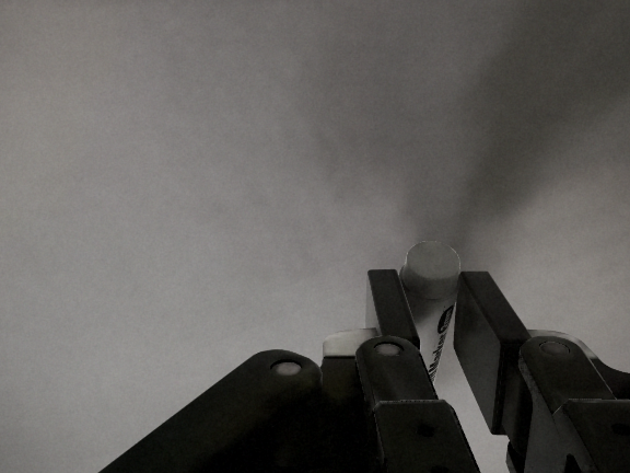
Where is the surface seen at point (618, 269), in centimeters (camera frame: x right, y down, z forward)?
(9.8, 1.1, 22.4)

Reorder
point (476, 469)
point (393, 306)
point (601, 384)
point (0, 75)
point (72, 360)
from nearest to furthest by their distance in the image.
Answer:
point (476, 469)
point (601, 384)
point (393, 306)
point (0, 75)
point (72, 360)

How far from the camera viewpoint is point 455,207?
0.668 feet

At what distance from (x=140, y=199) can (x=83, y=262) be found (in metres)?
0.034

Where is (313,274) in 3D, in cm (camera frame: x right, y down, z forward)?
(-0.1, 1.2, 22.2)

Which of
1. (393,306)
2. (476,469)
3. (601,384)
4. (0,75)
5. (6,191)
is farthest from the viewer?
(6,191)

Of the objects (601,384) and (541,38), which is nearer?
(601,384)

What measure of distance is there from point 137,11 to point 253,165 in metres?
0.051

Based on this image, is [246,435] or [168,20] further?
[168,20]

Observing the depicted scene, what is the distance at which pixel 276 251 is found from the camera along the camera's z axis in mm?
215

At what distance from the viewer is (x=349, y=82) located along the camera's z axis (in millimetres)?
174

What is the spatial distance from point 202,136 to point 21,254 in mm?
75

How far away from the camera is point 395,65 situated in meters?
0.171

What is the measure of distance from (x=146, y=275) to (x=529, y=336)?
12.9 cm

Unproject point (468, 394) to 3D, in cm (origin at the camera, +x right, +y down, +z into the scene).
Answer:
(6.0, 6.2, 27.1)

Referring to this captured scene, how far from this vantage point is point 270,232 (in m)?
0.209

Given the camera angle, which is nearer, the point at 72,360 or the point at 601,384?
the point at 601,384

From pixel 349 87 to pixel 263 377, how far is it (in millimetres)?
87

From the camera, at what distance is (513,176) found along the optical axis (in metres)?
0.196

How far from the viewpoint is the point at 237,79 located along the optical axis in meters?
0.173

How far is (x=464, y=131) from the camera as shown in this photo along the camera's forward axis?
185mm

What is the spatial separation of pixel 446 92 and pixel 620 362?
0.467ft

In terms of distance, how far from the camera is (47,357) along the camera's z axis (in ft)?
0.818
